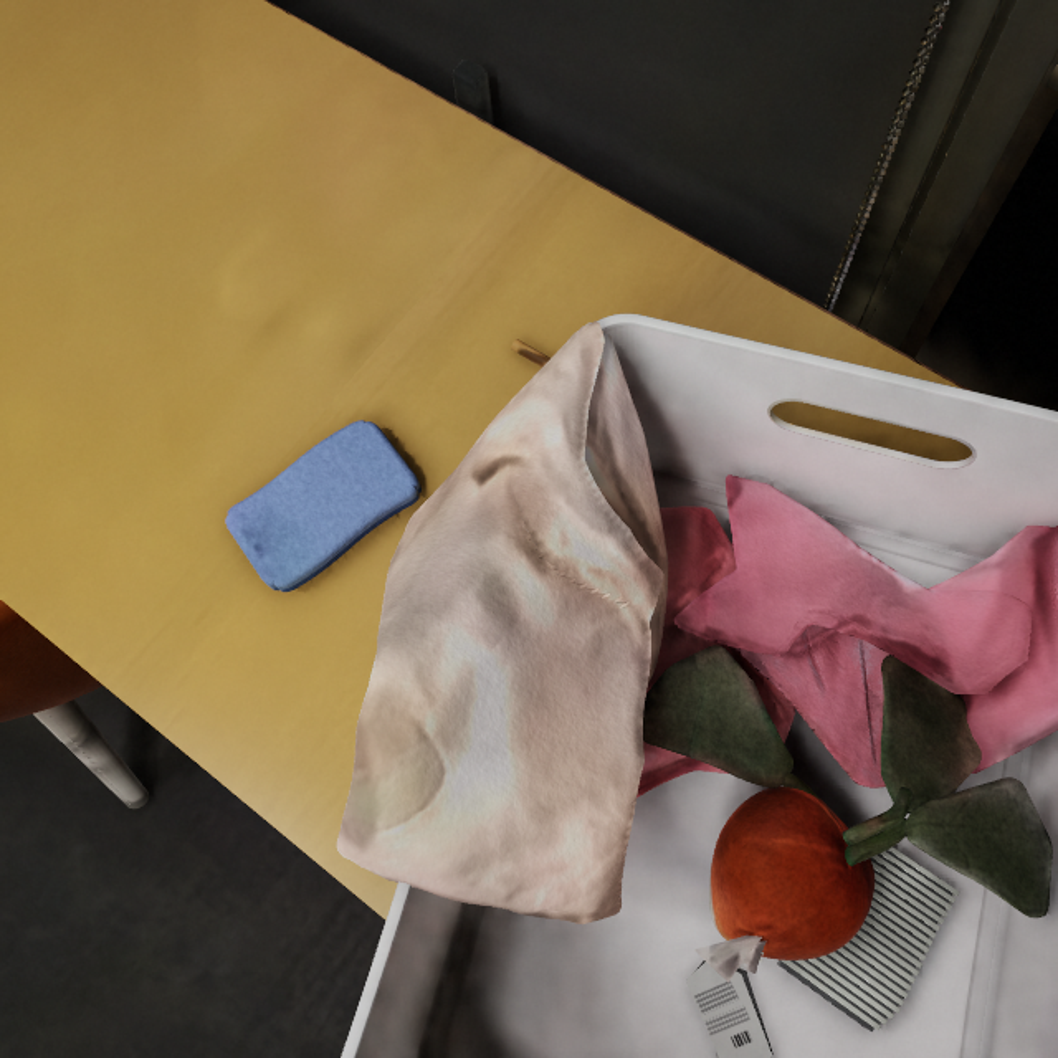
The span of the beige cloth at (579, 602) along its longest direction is 24.9 cm.
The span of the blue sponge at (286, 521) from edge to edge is 6.4 cm.
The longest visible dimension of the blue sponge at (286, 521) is 11.0 cm.
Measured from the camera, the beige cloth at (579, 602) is 43.1 cm away.
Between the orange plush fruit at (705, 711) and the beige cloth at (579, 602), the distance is 11.2 cm.
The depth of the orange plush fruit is 50.1 cm.
